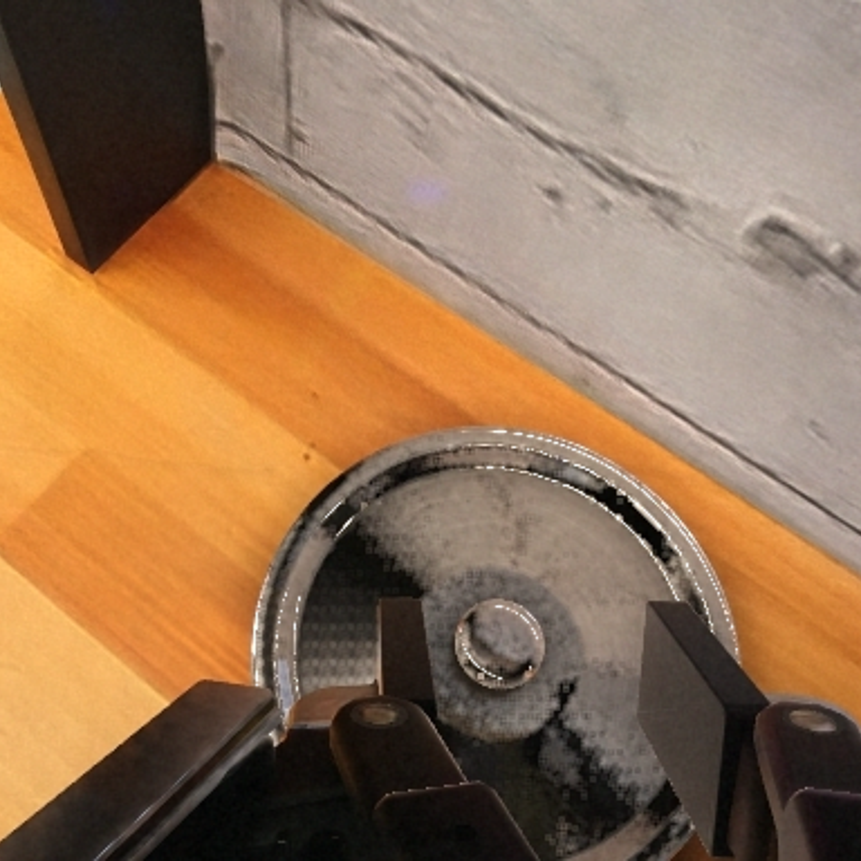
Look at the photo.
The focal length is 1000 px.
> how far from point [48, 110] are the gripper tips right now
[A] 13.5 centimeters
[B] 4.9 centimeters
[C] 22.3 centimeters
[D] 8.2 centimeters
[A]
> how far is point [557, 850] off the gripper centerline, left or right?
Right: 1.0 centimeters
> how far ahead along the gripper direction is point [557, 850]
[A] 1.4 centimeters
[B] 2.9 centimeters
[A]
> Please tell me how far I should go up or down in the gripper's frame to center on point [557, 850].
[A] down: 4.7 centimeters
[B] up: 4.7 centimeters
[A]
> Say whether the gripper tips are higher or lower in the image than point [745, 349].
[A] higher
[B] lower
[B]
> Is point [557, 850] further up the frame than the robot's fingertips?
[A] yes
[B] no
[B]
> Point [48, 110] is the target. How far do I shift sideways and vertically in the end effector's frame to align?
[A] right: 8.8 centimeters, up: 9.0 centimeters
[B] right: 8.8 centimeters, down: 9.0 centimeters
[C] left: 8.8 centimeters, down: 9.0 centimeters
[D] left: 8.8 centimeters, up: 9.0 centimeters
[D]
